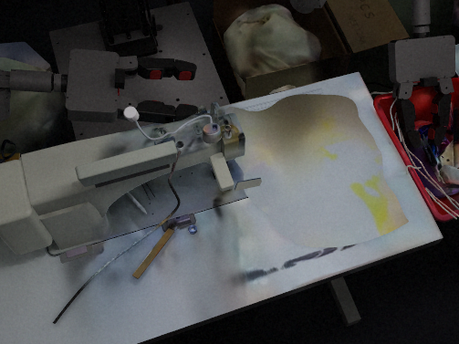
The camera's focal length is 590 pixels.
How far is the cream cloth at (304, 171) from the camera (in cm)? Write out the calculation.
Real size ≈ 37.4 cm
Opposite edges: (246, 195), (375, 143)
Size in the image = √((375 − 246)² + (195 − 143)²) = 139 px
Depth = focal length × real size ÷ size in the image = 590 × 37.4 ÷ 139 = 158.7 cm
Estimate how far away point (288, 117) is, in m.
1.575
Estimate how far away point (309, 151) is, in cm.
152.4
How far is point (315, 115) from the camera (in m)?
1.590
